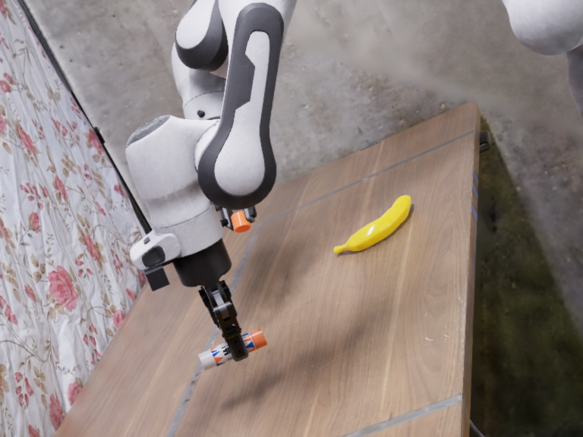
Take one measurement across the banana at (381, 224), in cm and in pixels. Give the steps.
True size ≈ 14.0 cm
Opposite edges: (349, 250), (410, 203)
Apparent size = √((410 - 349)² + (250 - 203)²) = 77 px
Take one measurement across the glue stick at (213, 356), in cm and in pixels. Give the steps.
True size ≈ 4.3 cm
Opposite edges: (201, 362), (229, 350)
Apparent size = √((229 - 201)² + (362 - 350)²) = 30 px
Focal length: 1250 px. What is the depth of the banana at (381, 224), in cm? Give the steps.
Distance from the camera = focal length · true size / apparent size = 1250 · 14.0 / 77 = 227.3 cm
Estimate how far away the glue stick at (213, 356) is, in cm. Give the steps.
Distance from the camera = focal length · true size / apparent size = 1250 · 4.3 / 30 = 179.2 cm
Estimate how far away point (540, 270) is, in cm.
277.8
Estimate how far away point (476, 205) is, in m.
2.12
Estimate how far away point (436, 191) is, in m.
2.23
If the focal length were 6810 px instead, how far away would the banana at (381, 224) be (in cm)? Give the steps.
Distance from the camera = focal length · true size / apparent size = 6810 · 14.0 / 77 = 1238.2 cm
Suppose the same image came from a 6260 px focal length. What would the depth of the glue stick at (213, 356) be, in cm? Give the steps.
Distance from the camera = focal length · true size / apparent size = 6260 · 4.3 / 30 = 897.3 cm
